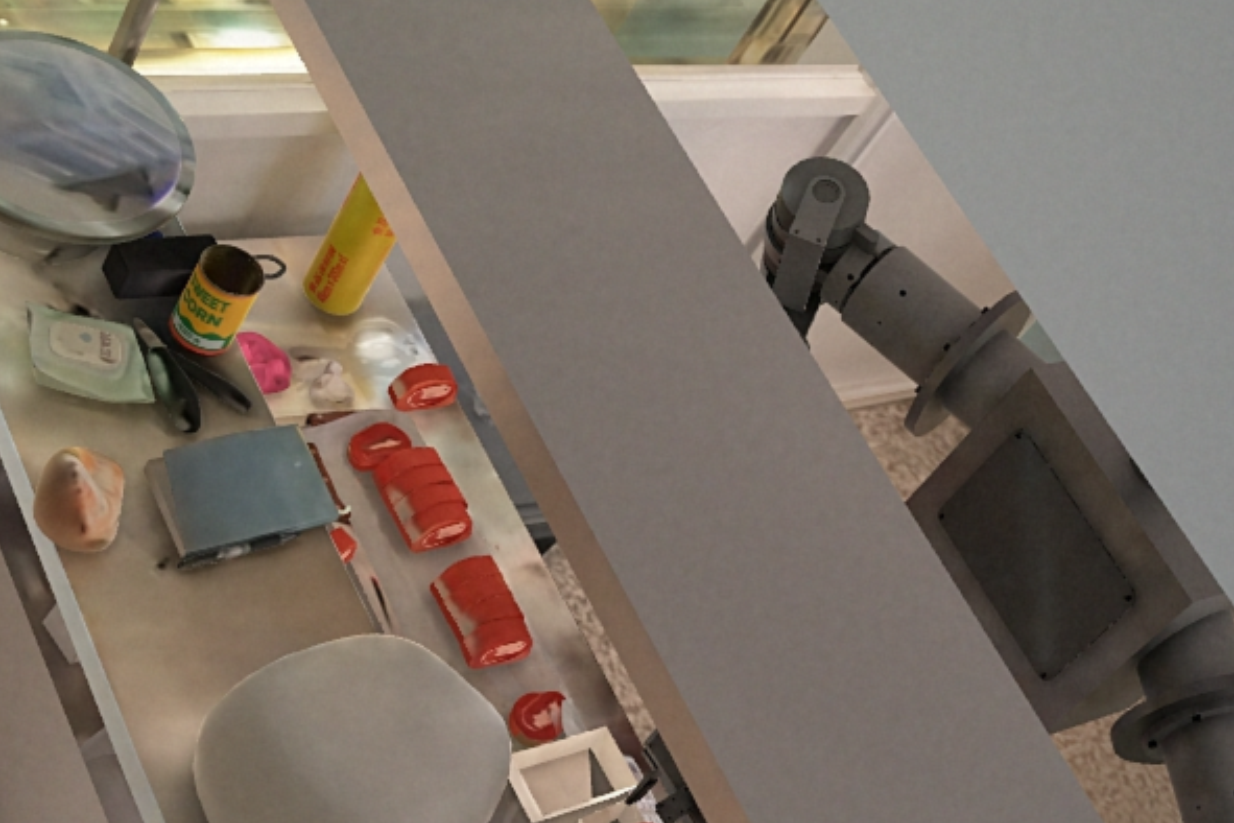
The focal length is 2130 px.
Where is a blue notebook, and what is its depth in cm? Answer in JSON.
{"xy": [268, 483], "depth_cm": 229.2}
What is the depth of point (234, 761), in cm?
197.7
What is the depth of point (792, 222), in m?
2.547
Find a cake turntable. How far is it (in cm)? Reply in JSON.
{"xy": [44, 184], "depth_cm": 228.7}
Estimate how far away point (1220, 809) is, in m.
2.244
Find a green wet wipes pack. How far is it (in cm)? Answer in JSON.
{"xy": [74, 358], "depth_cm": 226.1}
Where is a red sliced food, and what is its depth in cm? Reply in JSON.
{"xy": [497, 638], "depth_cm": 264.4}
